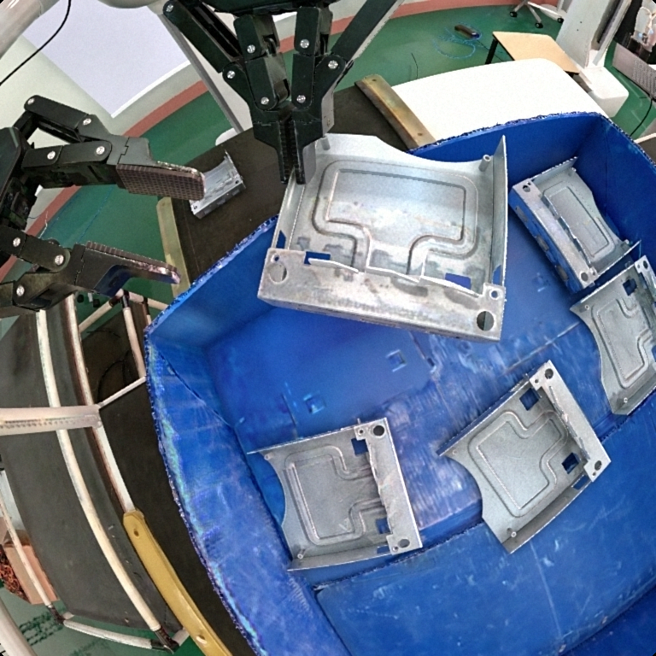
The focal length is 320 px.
Compute the depth difference, the surface at (185, 161) minus the surface at (625, 304).
A: 1406 millimetres
B: 975 millimetres
A: 1406 millimetres
The surface at (573, 325) or the silver metal accessory at (354, 203): which one is nearer the camera?
A: the surface at (573, 325)
B: the silver metal accessory at (354, 203)
B: the silver metal accessory at (354, 203)
Give me the depth of the surface at (129, 380).
A: 522 millimetres
B: 984 millimetres
B: 984 millimetres
How far does the surface at (525, 474) lie from the point of view of this shot?
A: 438 millimetres
B: 206 millimetres
B: 206 millimetres
How far does the surface at (183, 417) sit from the silver metal accessory at (354, 203)?
A: 87 millimetres
B: 188 millimetres
B: 188 millimetres
How far does the camera sit from the surface at (183, 417)?
A: 377 millimetres
B: 214 millimetres
B: 214 millimetres
Guess how far the surface at (545, 73) is from the lens.
A: 1489 millimetres
B: 884 millimetres
C: 525 millimetres
D: 312 millimetres
C: 525 millimetres
